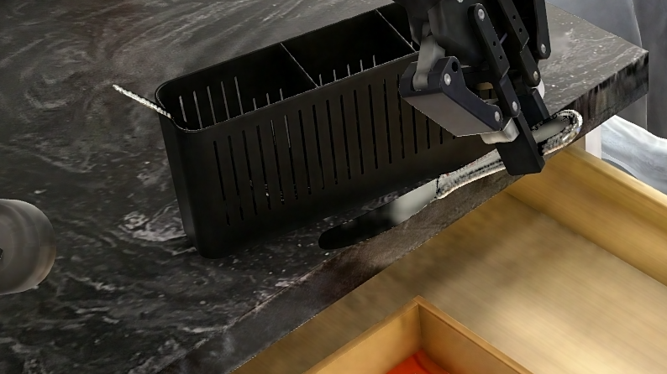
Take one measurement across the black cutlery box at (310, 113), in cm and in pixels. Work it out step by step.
True size ≈ 12.4 cm
Opposite edges: (282, 41), (347, 209)
Size in the image = √((347 − 282)² + (209 − 41)²) = 180 px
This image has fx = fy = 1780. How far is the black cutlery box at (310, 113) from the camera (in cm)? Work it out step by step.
Distance from the camera = focal length × true size ÷ size in the image = 1780 × 12.4 ÷ 180 = 122.6 cm
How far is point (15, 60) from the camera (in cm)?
139.4
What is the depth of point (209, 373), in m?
1.137
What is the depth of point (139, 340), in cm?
112.5
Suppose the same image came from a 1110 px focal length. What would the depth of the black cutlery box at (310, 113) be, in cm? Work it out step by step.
Distance from the camera = focal length × true size ÷ size in the image = 1110 × 12.4 ÷ 180 = 76.5 cm
